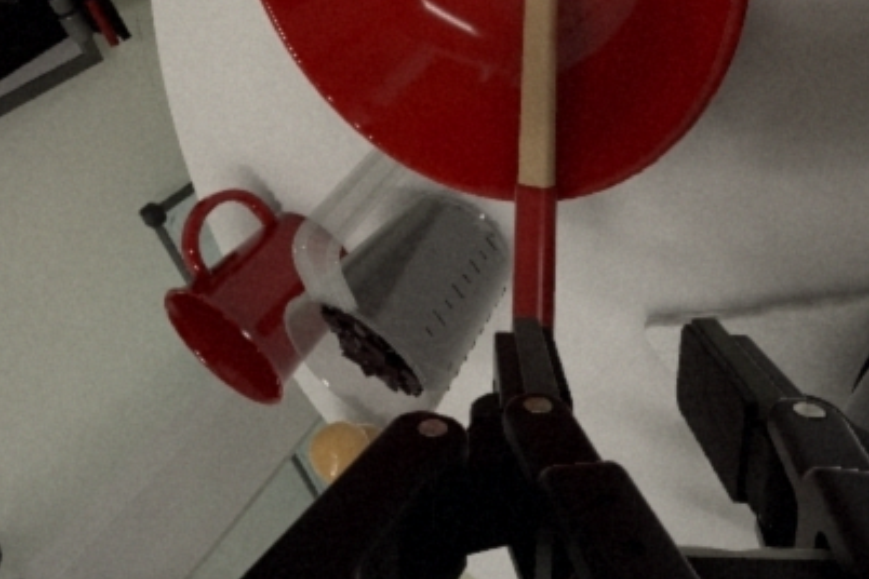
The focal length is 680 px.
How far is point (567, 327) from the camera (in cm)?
34.6
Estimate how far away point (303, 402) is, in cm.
96.3
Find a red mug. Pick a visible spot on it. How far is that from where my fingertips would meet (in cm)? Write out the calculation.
Where the fingertips would meet: at (612, 359), depth ≈ 16.5 cm
Red mug: at (217, 305), depth ≈ 36.4 cm
Ahead = object depth - fingertip depth = 36.4 - 16.5 = 19.9 cm
Right of the fingertips ≈ -15.6 cm
Down from the fingertips ≈ 1.7 cm
Total distance = √(ahead² + right² + down²) = √(19.9² + (-15.6)² + 1.7²) = 25.3 cm
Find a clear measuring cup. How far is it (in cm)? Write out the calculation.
Location: (424, 245)
Opposite edges: (326, 388), (443, 192)
Apparent size = √((443 - 326)² + (388 - 192)²) = 228 px
Physical size ≈ 11.0 cm
Depth = focal length · physical size / apparent size = 680 · 11.0 / 228 = 32.8 cm
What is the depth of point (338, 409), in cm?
58.5
